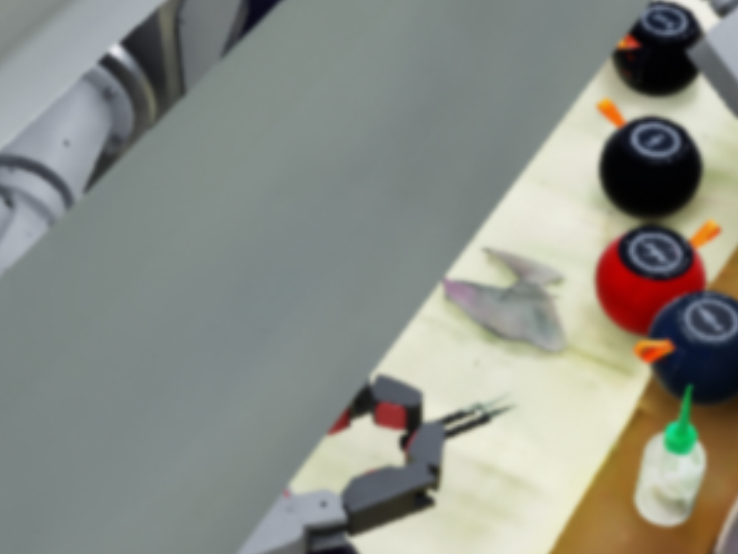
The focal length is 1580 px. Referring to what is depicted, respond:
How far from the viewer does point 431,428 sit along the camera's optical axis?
4.928 feet

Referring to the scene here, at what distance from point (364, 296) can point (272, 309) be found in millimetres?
129

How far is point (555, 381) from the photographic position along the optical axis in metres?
1.831

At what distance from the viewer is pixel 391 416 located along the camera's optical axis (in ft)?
5.036

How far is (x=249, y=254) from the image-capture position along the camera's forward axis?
0.801 meters

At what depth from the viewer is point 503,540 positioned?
1677mm

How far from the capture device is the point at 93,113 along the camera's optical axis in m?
1.461

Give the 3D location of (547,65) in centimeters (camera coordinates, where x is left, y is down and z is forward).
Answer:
(-12.8, -15.0, 113.0)

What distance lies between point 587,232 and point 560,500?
16.66 inches

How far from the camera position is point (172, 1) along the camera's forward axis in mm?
1508

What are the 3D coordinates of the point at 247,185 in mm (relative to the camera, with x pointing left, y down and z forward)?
(58, -44, 769)

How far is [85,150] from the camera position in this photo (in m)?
1.439

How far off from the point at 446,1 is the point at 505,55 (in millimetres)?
138

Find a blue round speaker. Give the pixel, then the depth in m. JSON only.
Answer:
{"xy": [674, 349], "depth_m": 1.741}

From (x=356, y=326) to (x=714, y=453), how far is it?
2.879 feet
